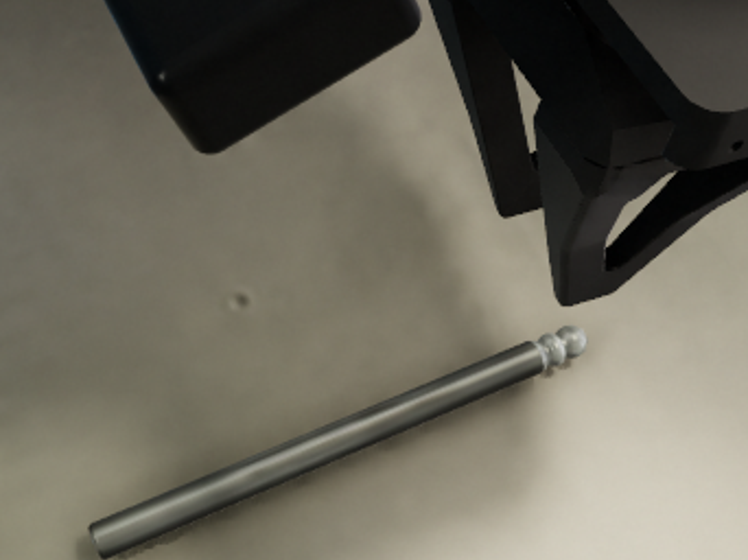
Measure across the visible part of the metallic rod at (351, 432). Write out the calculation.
Actual size: about 14.1 cm
Edges: (94, 543), (585, 332)
Apparent size = sqrt((585 - 94)^2 + (543 - 332)^2) = 534 px
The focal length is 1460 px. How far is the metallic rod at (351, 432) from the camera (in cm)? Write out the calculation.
Depth = focal length * actual size / apparent size = 1460 * 14.1 / 534 = 38.6 cm
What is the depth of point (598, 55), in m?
0.25
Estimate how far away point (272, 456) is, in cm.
37.3
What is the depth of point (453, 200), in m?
0.42
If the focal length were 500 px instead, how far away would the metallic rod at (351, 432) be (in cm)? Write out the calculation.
Depth = focal length * actual size / apparent size = 500 * 14.1 / 534 = 13.2 cm
